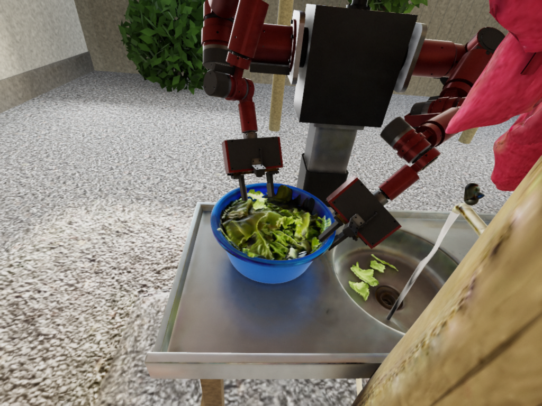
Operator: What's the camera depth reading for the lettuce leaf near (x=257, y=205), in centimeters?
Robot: 72.7
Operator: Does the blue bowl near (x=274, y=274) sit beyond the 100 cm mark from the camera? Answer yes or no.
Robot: no
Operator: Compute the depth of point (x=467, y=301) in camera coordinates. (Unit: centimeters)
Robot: 25.3
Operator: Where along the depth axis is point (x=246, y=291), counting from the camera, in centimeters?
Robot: 65.9
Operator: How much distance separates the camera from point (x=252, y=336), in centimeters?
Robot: 57.3
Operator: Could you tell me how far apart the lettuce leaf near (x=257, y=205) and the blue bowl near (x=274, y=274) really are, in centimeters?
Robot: 19.0
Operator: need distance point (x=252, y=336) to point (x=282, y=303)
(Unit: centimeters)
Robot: 10.5
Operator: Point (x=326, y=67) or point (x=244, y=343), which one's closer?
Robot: point (x=244, y=343)
